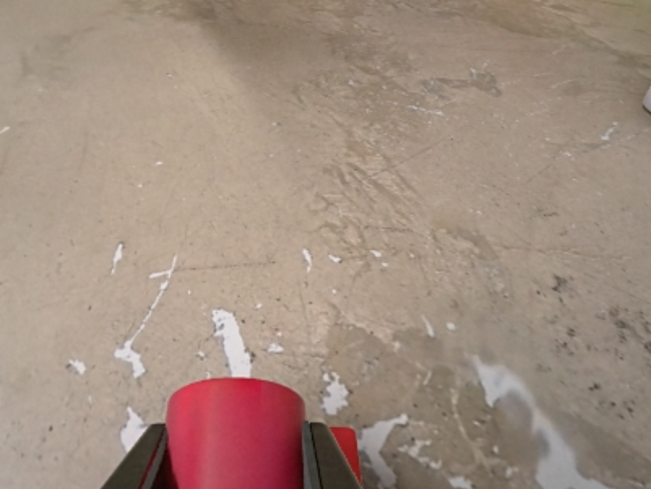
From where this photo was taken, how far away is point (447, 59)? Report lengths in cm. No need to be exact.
roughly 35 centimeters
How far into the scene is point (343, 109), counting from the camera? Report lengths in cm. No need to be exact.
roughly 30 centimeters
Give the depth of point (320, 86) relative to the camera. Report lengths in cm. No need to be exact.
roughly 31 centimeters
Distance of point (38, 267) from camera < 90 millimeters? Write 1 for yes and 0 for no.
0
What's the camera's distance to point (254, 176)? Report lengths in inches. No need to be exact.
roughly 10 inches
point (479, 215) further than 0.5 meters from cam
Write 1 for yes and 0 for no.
0
